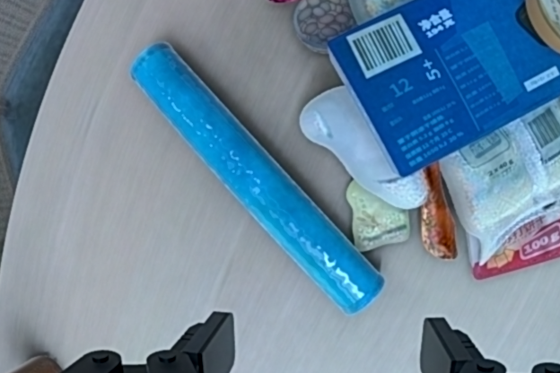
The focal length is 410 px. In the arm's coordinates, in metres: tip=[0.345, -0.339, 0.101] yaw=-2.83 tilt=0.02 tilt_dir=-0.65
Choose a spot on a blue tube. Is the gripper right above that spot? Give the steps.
Blue tube: pixel (157, 75)
Going straight down, the gripper lands at: (334, 243)
Gap right in the image ~ -0.152 m
Gap up in the image ~ 0.137 m
Image right, in the arm's axes = (cos(yaw), sin(yaw)) = (cos(-2.83), sin(-2.83)) = (-0.952, -0.307)
Image up, in the arm's axes = (-sin(yaw), cos(yaw)) = (0.307, -0.952)
Move = gap right * image right + gap up * image up = -0.152 * (-0.952, -0.307) + 0.137 * (0.307, -0.952) = (0.187, -0.084) m
New position = tip + move = (0.345, -0.339) + (0.187, -0.084) = (0.532, -0.423) m
Distance to move = sqrt(0.187**2 + (-0.084)**2) = 0.205 m
Lined up (within 0.02 m)? 0.205 >= 0.02, so no
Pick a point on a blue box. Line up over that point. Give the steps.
Blue box: pixel (446, 95)
Going straight down, the gripper lands at: (334, 243)
Gap right in the image ~ 0.071 m
Gap up in the image ~ 0.110 m
Image right, in the arm's axes = (cos(yaw), sin(yaw)) = (cos(-2.83), sin(-2.83)) = (-0.952, -0.307)
Image up, in the arm's axes = (-sin(yaw), cos(yaw)) = (0.307, -0.952)
Move = gap right * image right + gap up * image up = 0.071 * (-0.952, -0.307) + 0.110 * (0.307, -0.952) = (-0.034, -0.127) m
New position = tip + move = (0.345, -0.339) + (-0.034, -0.127) = (0.311, -0.466) m
Distance to move = sqrt((-0.034)**2 + (-0.127)**2) = 0.131 m
Lined up to begin with (within 0.02 m)? 0.131 >= 0.02, so no
